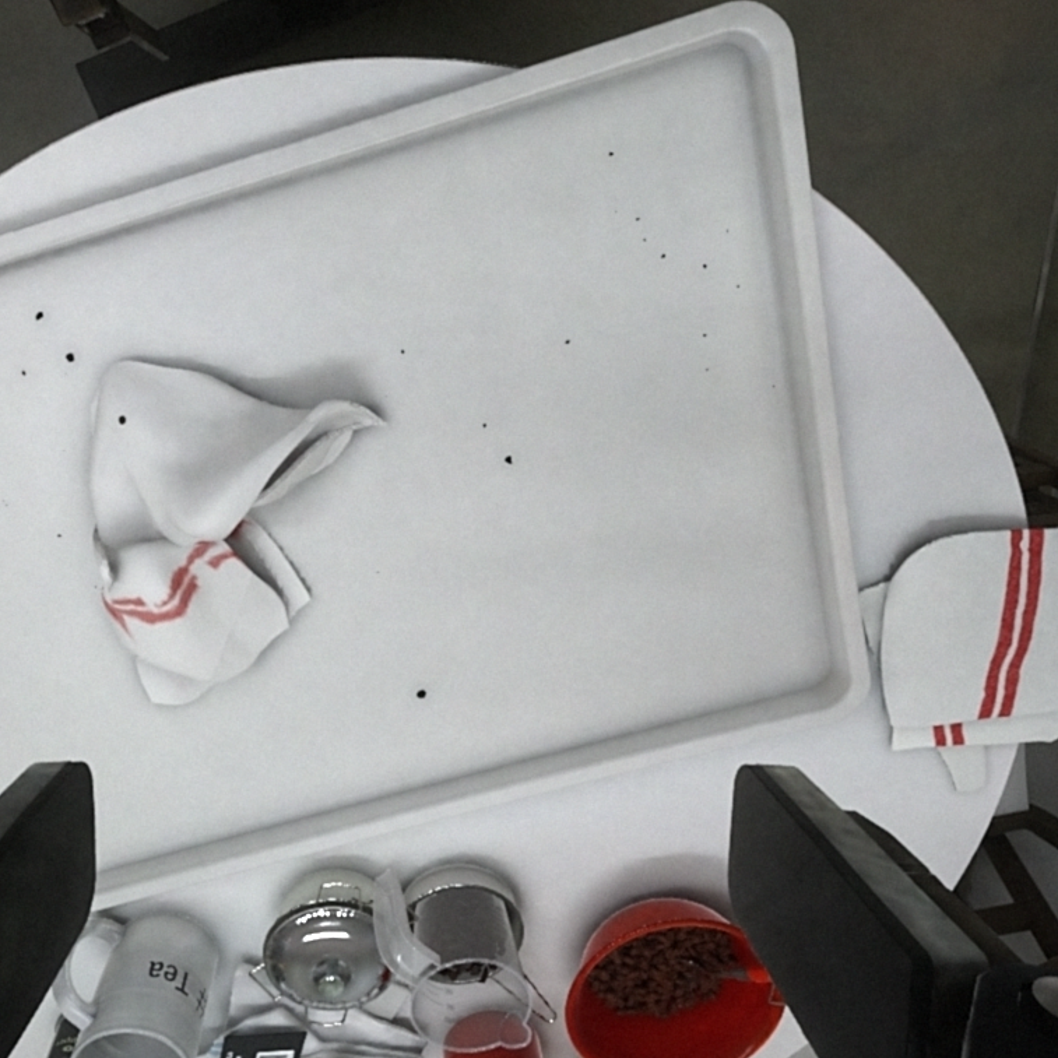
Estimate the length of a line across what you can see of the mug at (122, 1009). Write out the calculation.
Physical size ≈ 10.4 cm
Endpoints: (53, 994), (202, 1026)
Size in the image = sqrt((202 - 53)^2 + (1026 - 994)^2) = 152 px
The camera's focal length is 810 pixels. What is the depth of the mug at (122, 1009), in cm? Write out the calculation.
Depth = focal length * physical size / size in the image = 810 * 10.4 / 152 = 55.4 cm
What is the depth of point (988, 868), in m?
1.407
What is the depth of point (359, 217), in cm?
46.4
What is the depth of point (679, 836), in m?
0.616
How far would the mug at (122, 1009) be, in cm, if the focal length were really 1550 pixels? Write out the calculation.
Depth = focal length * physical size / size in the image = 1550 * 10.4 / 152 = 106.1 cm
